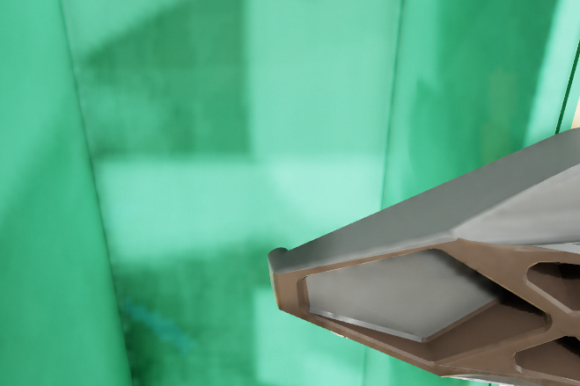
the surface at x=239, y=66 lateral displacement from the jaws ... left by 0.3 cm
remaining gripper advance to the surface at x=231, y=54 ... 3.1 cm
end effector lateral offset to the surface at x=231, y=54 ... left by 0.4 cm
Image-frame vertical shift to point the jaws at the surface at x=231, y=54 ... up
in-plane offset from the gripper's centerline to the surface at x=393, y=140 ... right by 2.5 cm, up by 3.2 cm
